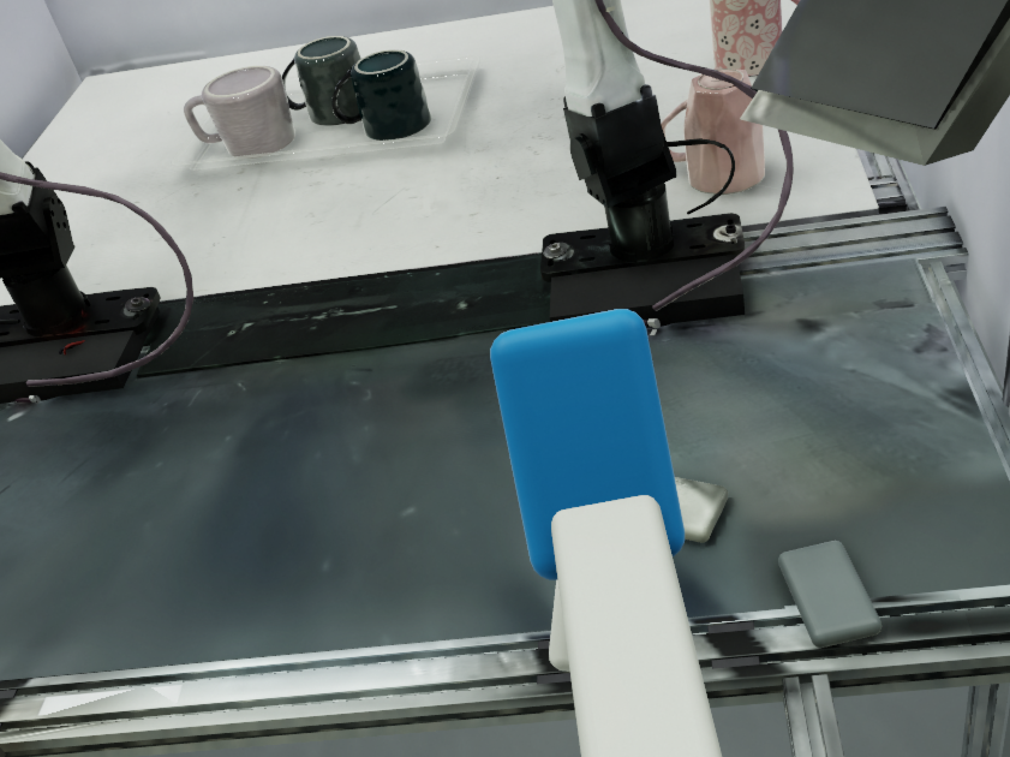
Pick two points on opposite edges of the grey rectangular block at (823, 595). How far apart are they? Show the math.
True span ≈ 4.8 cm
Edges: (797, 607), (860, 580)
Span in the image = √((860 - 797)² + (607 - 580)²) = 69 px
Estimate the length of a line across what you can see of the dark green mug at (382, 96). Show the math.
True span ≈ 12.6 cm
Edges: (333, 111), (422, 85)
Span in the image = √((422 - 333)² + (111 - 85)²) = 93 px
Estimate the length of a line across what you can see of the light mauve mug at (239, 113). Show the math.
True span ≈ 13.9 cm
Edges: (189, 125), (287, 103)
Span in the image = √((287 - 189)² + (125 - 103)²) = 100 px
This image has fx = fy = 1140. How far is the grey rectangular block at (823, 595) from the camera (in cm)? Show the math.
Depth = focal length × true span / span in the image = 1140 × 4.8 / 69 = 79.3 cm
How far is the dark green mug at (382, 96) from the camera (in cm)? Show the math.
Depth = focal length × true span / span in the image = 1140 × 12.6 / 93 = 154.5 cm
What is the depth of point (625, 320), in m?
0.336
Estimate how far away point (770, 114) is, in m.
0.654
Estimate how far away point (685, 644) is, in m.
0.292
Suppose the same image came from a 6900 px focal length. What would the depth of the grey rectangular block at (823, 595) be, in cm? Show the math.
Depth = focal length × true span / span in the image = 6900 × 4.8 / 69 = 480.0 cm
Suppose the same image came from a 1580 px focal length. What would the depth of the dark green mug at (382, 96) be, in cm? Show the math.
Depth = focal length × true span / span in the image = 1580 × 12.6 / 93 = 214.1 cm
